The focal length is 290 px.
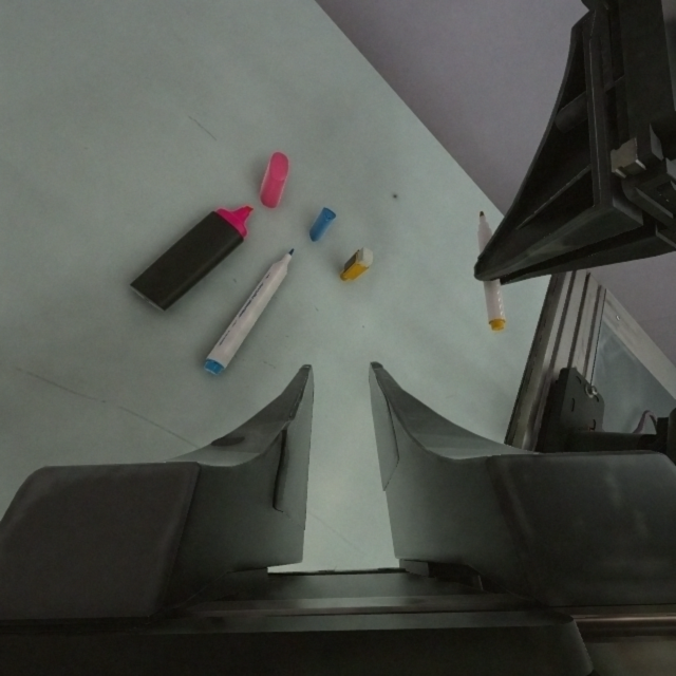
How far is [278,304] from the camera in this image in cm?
22.0

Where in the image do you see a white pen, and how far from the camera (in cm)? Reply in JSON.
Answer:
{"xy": [216, 358], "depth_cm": 18.1}

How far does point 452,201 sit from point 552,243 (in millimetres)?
246

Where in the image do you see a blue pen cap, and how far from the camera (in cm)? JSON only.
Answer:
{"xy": [326, 219], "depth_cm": 22.1}

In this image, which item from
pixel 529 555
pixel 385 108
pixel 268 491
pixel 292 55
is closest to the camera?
pixel 529 555

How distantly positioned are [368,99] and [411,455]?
15.17 inches

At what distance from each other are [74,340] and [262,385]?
108 mm

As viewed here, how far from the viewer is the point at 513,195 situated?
427 millimetres

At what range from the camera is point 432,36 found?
13.56 inches

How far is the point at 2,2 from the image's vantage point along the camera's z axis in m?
0.185

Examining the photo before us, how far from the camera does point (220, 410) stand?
0.186 m

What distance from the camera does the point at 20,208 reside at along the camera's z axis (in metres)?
0.165

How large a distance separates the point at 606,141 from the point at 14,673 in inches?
7.44

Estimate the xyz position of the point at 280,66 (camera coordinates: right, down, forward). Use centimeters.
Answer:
(-5.5, -26.1, 27.5)

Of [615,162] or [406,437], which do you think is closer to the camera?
[406,437]

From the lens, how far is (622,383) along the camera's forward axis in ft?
1.332

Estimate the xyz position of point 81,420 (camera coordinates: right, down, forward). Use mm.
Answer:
(-139, 45, 156)

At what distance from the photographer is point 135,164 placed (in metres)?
0.198

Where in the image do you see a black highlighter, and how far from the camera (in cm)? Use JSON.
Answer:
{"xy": [163, 273], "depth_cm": 17.7}

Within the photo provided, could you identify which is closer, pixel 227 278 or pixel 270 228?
pixel 227 278

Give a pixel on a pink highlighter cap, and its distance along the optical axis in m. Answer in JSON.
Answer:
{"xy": [273, 187], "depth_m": 0.215}
